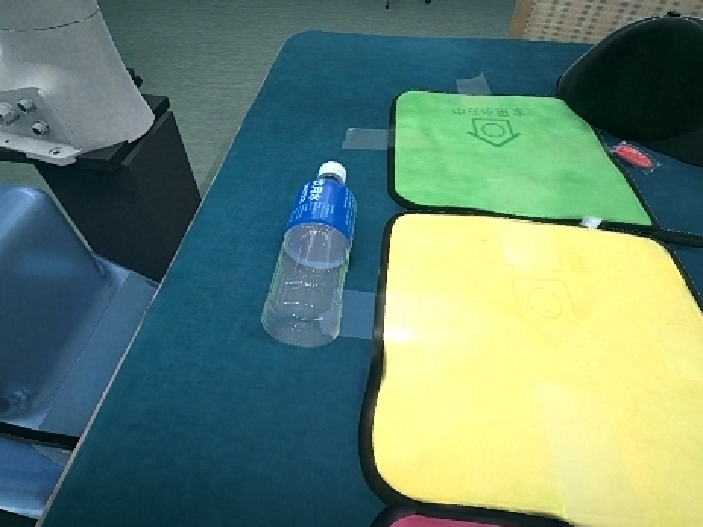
the yellow towel at x=465, y=347 → the black cap at x=691, y=67 length (inches): 18.5
sensor-to-yellow towel at x=465, y=347 distance (inches): 13.1
the green towel at x=447, y=161 behind the clear plastic bottle at x=327, y=236 (depth) (inches): 6.7
more distant of point x=448, y=384 / point x=155, y=225: point x=155, y=225
the small red wrapped candy at x=639, y=158 depth value (inches): 20.0
distance from camera to the black cap at x=691, y=67 (inches): 19.2
